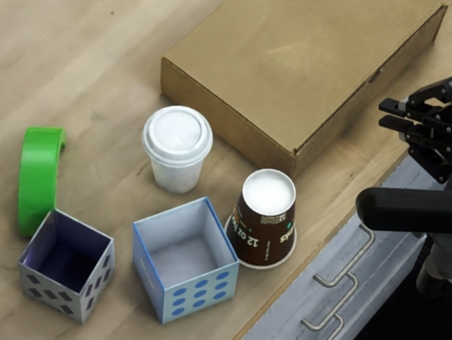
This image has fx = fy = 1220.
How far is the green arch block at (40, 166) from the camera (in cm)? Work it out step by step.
Real size ≈ 13.1 cm
Edges: (31, 235), (46, 127)
Apparent size = sqrt((46 - 31)^2 + (235 - 127)^2) = 109 px
Depth = focal length * real size / apparent size = 1220 * 13.1 / 109 = 146.6 cm
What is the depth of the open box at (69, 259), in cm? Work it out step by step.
Real size ≈ 10.7 cm
Edges: (45, 304), (88, 225)
Apparent size = sqrt((88 - 45)^2 + (304 - 225)^2) = 90 px
Depth = focal length * real size / apparent size = 1220 * 10.7 / 90 = 145.0 cm
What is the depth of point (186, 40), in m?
1.521
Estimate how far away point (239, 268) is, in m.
1.458
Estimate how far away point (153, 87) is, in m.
1.582
